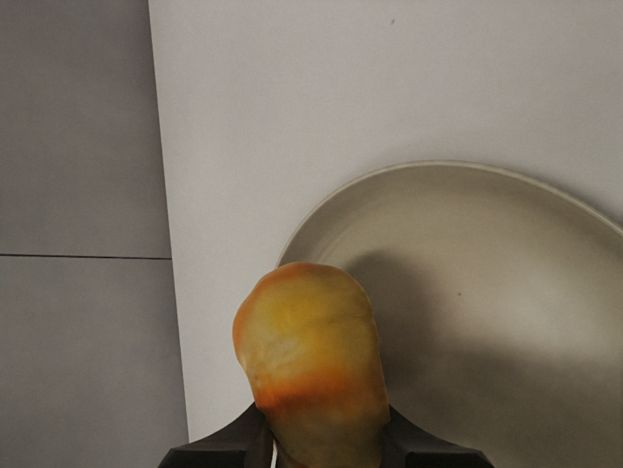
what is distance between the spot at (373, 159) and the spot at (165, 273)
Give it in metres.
0.279 metres.
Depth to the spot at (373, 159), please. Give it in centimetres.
21.5 centimetres.
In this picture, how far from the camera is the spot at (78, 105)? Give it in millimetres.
373 millimetres.
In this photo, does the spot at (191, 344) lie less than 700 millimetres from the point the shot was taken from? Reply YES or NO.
YES.
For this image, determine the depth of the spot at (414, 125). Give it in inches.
7.8 inches.
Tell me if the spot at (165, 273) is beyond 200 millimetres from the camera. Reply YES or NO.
YES.
